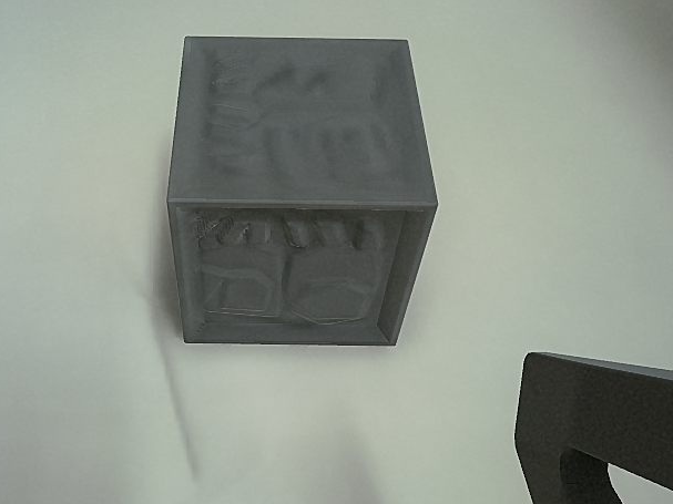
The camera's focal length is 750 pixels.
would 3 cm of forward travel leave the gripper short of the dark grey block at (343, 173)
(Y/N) Y.
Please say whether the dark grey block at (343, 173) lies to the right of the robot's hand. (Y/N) Y.
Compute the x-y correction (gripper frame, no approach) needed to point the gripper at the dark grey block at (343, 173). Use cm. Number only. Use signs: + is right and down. 2, -2
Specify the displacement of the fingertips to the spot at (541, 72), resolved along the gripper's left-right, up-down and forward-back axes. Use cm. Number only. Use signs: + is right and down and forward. 10, -3, 17
